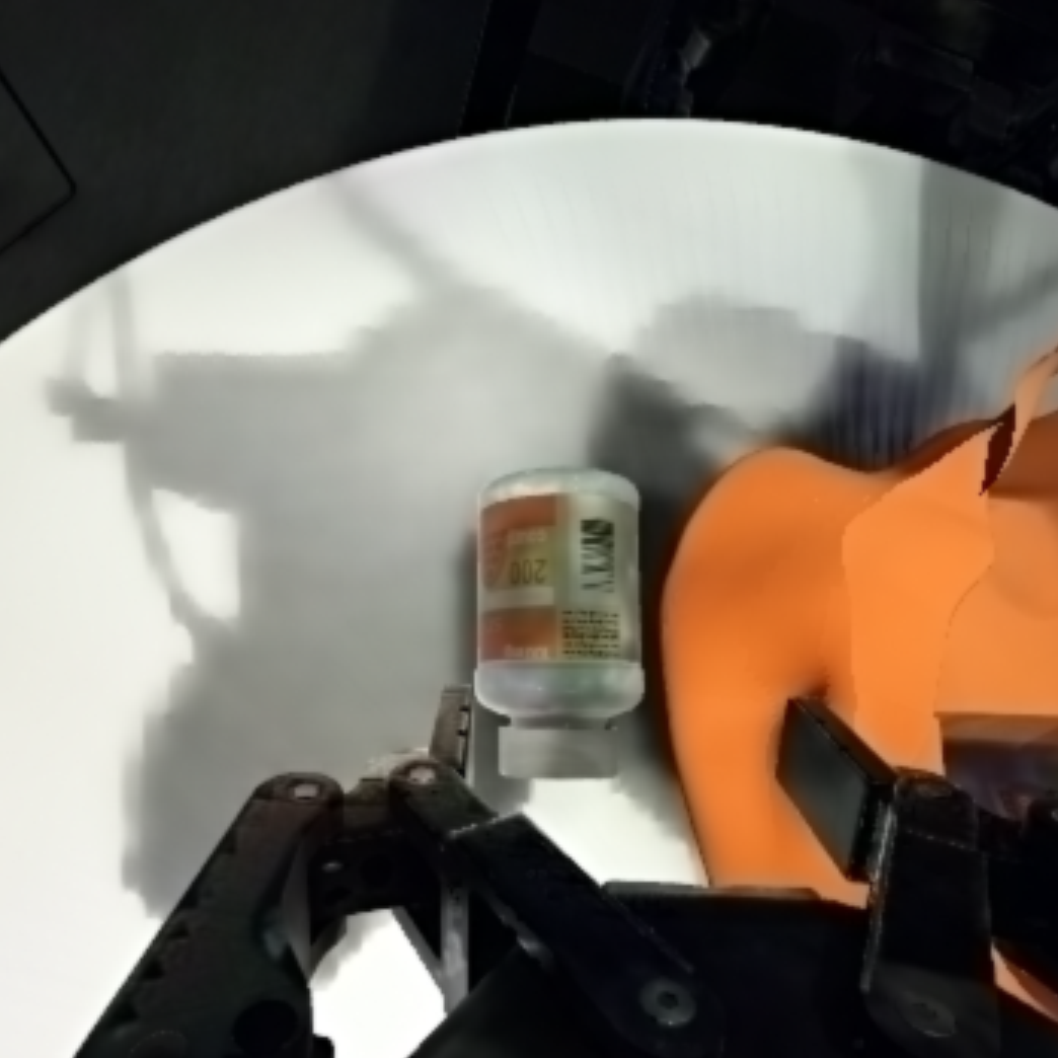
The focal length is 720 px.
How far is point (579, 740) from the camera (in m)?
0.221
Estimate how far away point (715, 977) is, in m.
0.083
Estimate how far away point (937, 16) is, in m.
0.387
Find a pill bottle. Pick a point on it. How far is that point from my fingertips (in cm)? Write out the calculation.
Where the fingertips would meet: at (626, 721), depth ≈ 17.3 cm
Pill bottle: at (560, 646), depth ≈ 21.7 cm
Ahead = object depth - fingertip depth = 21.7 - 17.3 = 4.4 cm
Right of the fingertips ≈ -1.0 cm
Down from the fingertips ≈ -1.5 cm
Total distance = √(ahead² + right² + down²) = √(4.4² + (-1.0)² + (-1.5)²) = 4.8 cm
